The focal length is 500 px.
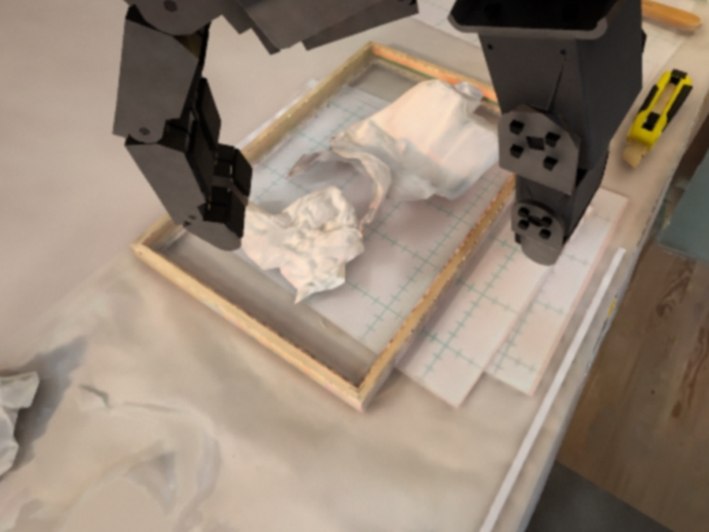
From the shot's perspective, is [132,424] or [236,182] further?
[132,424]

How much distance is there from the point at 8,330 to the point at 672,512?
1262 millimetres

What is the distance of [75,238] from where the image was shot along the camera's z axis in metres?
0.413

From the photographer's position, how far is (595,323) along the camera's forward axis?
34.3 cm

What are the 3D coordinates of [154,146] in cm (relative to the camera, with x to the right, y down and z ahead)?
(-7.8, -4.7, 20.2)

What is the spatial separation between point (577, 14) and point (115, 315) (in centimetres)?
35.8

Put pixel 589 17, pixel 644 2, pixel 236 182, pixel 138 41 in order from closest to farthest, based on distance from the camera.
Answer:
pixel 589 17
pixel 138 41
pixel 236 182
pixel 644 2

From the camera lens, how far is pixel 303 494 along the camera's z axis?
11.68 inches

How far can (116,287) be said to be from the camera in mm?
385

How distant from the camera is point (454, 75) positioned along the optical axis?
46.9cm

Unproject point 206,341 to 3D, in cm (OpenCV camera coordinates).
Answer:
(-10.2, 5.3, 35.5)

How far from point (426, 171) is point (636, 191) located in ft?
0.590

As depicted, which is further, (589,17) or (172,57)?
(172,57)

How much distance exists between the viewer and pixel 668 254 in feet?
4.628

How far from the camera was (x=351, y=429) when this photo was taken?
31.5 cm

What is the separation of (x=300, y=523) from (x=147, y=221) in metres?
0.263

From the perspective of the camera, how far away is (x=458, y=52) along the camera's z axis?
0.523 m
